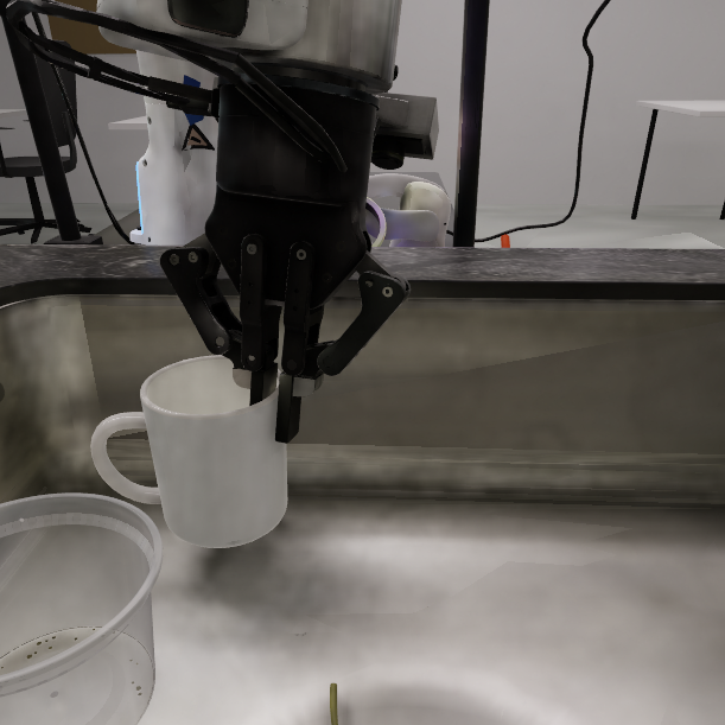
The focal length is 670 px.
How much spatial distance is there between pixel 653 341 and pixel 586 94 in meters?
0.473

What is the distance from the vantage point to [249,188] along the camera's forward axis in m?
0.305

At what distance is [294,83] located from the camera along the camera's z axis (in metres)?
0.289

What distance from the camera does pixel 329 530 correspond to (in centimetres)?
42.2

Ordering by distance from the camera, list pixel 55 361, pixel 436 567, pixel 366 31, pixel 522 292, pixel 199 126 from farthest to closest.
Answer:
pixel 199 126, pixel 55 361, pixel 522 292, pixel 436 567, pixel 366 31

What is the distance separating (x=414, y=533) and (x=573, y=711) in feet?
0.474

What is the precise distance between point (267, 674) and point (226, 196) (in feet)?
0.777

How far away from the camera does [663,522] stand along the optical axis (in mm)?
425

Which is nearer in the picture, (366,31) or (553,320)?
(366,31)

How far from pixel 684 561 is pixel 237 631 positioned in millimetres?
264

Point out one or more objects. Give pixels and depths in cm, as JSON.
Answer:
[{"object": "container", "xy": [74, 633], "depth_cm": 34.4}, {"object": "white mug", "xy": [199, 474], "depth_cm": 34.5}]

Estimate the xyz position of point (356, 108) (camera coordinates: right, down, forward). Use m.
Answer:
(-0.003, -0.113, 0.305)

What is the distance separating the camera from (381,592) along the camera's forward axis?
14.66 inches

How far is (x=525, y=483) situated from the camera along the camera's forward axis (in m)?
0.460

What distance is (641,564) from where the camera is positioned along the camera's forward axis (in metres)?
0.391

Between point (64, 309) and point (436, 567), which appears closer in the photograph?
point (436, 567)

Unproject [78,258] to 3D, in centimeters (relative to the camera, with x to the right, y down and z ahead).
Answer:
(-20.3, -7.4, 48.3)

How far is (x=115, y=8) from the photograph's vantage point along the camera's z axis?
0.873ft
